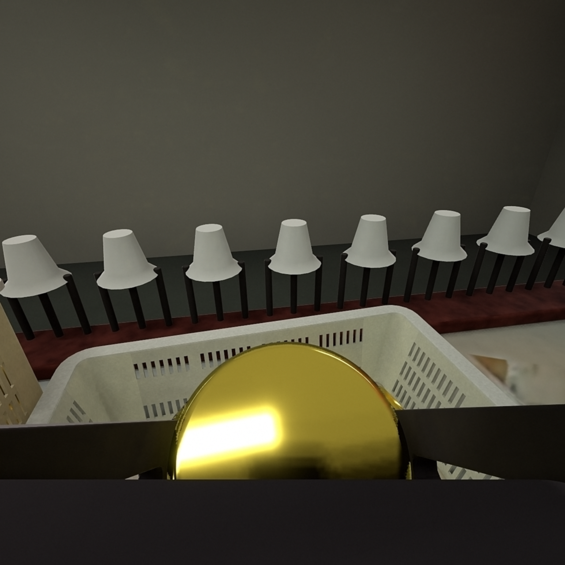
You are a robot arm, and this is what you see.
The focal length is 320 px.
1. How distant is the white crate at (x=105, y=393) from the point at (x=452, y=409), in cm? Format: JSON
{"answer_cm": 47.9}
2. How far back from the lens is the point at (x=45, y=279), in cm? Format: JSON
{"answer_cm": 53.8}
3. Depth ordering question: the white crate at (x=105, y=393) in front of the point at (x=265, y=412) relative to the camera? Format: JSON
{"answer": false}
4. Estimate the camera's range to the point at (x=170, y=321). Use cm. Format: JSON
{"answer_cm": 63.3}
5. How far from the camera would you say the point at (x=452, y=409) is, in cm? Format: JSON
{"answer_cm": 5.9}
6. How far away from the viewer does the point at (x=140, y=445) sit, in cm? Format: JSON
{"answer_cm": 6.5}
7. Straight-line distance, the point at (x=45, y=279) to the point at (x=239, y=511), in cm? Format: JSON
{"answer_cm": 65.6}
8. Which has the larger depth value, the point at (x=165, y=324) or the point at (x=239, y=511)? Format: JSON
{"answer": "point at (x=165, y=324)"}
